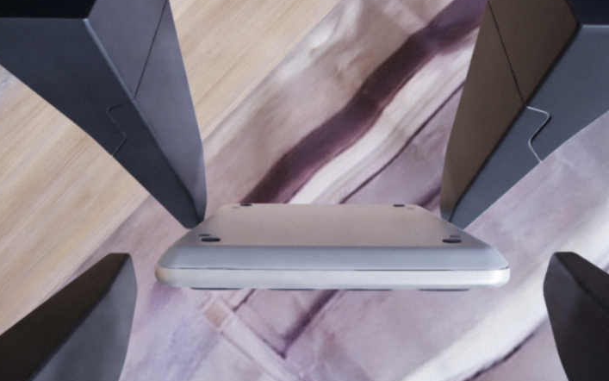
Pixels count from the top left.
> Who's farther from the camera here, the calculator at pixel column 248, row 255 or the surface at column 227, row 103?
The surface at column 227, row 103
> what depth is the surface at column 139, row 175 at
14.8 cm
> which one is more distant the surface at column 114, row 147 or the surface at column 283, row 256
The surface at column 114, row 147
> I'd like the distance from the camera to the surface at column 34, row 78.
11.9 cm
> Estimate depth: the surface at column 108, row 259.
13.2 cm
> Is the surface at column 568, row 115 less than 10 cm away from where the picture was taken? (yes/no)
No
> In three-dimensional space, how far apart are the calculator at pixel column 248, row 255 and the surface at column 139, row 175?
4.4 cm
